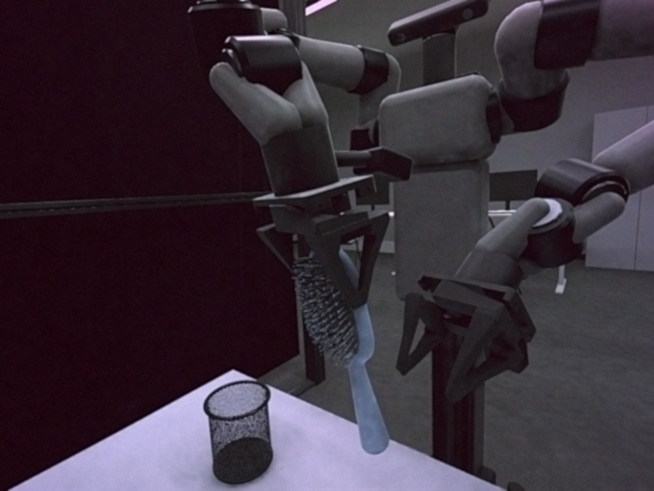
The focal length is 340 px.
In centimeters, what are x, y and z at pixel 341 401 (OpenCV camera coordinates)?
(7.1, 77.1, 166.6)

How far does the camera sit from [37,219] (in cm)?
105.5

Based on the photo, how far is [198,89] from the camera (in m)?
1.45

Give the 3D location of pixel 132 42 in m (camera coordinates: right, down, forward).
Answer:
(-0.725, -0.756, 1.254)

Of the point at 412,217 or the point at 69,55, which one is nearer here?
the point at 412,217

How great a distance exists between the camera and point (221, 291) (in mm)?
1588

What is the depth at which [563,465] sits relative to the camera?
3.988ft

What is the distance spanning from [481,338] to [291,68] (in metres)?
0.27

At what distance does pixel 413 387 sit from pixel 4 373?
1633 millimetres

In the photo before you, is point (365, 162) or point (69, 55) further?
point (69, 55)

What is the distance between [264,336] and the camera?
178.0 cm

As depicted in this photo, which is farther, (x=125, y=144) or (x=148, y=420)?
(x=125, y=144)

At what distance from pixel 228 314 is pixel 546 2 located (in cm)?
153.7

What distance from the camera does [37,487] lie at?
0.46 m

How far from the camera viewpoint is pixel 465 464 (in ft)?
2.57

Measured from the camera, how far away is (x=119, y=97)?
1.24m

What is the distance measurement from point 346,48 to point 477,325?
563mm
